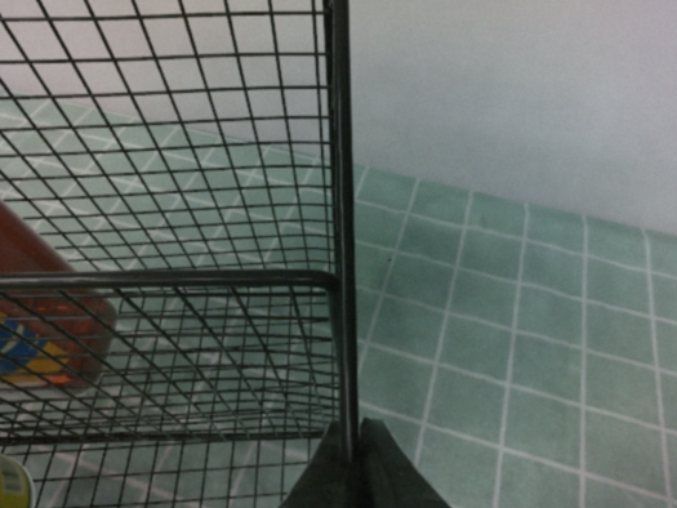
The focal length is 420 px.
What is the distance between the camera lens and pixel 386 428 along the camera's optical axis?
0.101 meters

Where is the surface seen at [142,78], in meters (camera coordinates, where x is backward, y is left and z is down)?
(-0.377, 0.170, -0.154)

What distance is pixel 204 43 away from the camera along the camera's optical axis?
326 millimetres

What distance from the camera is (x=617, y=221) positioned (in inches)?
13.14

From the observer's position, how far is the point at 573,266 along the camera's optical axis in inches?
12.22

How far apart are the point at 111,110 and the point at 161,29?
0.449 ft

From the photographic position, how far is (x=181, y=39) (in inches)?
12.99

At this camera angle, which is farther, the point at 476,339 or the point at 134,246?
the point at 134,246

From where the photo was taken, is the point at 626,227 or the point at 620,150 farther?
the point at 626,227

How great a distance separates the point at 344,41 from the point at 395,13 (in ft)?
0.647

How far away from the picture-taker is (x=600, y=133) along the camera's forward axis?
0.278m

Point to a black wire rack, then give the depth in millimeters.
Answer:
[346, 362], 88 millimeters

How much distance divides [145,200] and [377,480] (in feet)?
1.119

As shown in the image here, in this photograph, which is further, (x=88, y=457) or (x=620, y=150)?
(x=620, y=150)

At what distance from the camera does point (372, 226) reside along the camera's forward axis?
0.339 m

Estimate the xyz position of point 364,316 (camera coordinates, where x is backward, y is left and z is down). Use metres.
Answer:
(-0.295, -0.019, 0.044)

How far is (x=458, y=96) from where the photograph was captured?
290mm

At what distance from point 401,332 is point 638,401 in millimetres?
156
